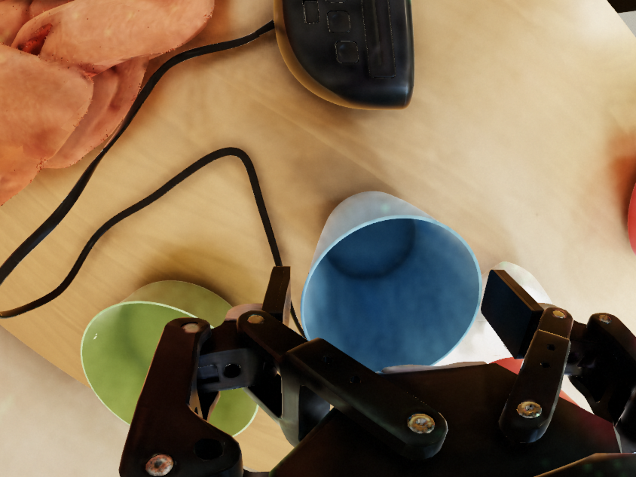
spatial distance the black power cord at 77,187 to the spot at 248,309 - 79 millimeters
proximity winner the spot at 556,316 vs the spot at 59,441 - The spot at 556,316
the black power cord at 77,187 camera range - 122 millimeters
